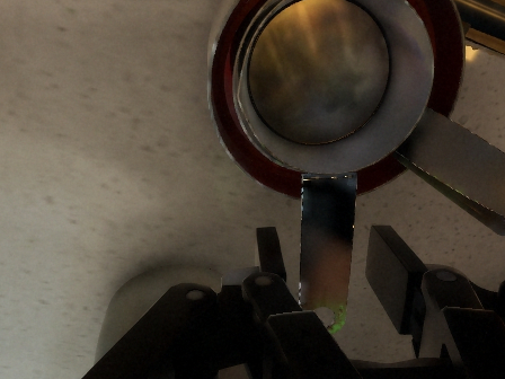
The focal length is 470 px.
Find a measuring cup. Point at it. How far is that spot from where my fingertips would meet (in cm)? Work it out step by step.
Where the fingertips would meet: pixel (320, 250), depth ≈ 17.3 cm
Measuring cup: pixel (439, 152), depth ≈ 15.7 cm
Ahead = object depth − fingertip depth = 15.7 − 17.3 = -1.6 cm
Right of the fingertips ≈ 3.7 cm
Down from the fingertips ≈ -3.3 cm
Distance = √(ahead² + right² + down²) = √((-1.6)² + 3.7² + (-3.3)²) = 5.2 cm
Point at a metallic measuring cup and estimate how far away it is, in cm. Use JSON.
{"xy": [293, 89], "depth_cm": 16.3}
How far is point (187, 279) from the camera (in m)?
0.229
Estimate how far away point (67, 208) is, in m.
0.213
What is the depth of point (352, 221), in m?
0.154
